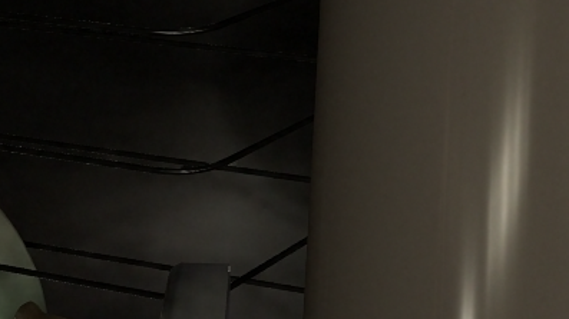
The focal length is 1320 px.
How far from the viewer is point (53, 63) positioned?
1.022ft

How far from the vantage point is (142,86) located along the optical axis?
0.307 m

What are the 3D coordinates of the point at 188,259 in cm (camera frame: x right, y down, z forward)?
(-2.4, 2.5, 32.4)

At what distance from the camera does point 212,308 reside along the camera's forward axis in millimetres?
142

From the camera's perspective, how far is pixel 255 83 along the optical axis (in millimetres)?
297

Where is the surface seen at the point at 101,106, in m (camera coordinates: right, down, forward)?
(-0.044, -0.013, 0.313)

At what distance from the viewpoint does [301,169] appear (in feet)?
0.994

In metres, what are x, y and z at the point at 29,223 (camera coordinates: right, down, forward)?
(-0.065, 0.016, 0.333)

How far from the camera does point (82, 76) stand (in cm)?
31.1

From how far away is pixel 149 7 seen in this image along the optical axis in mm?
297

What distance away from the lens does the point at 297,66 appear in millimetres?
292

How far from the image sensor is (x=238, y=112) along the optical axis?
11.88 inches
